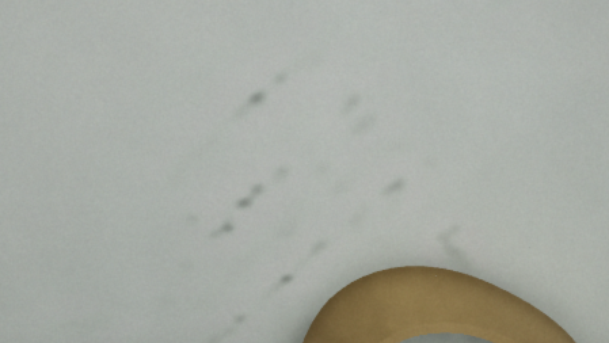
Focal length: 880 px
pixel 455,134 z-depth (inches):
4
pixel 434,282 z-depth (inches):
4
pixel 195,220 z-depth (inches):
4
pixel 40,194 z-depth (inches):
4
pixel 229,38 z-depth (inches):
3
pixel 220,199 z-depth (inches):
4
